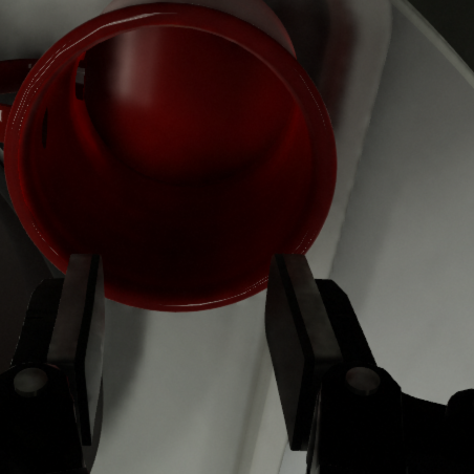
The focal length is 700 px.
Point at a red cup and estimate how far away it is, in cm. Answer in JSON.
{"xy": [165, 117], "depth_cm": 26.2}
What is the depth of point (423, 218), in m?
0.279
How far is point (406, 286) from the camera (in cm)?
29.6
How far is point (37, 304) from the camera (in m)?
0.137
